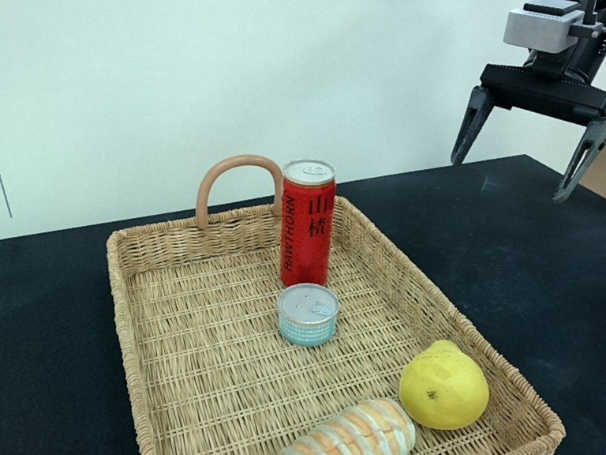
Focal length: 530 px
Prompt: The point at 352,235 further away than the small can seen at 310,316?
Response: Yes.

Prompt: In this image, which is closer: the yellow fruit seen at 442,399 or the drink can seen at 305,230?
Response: The yellow fruit.

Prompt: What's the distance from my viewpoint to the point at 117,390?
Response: Approx. 47.1 cm.

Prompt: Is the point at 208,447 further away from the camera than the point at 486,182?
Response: No.

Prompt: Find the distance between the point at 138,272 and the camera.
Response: Approx. 61.9 cm.

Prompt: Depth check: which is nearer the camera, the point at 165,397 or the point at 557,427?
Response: The point at 557,427.

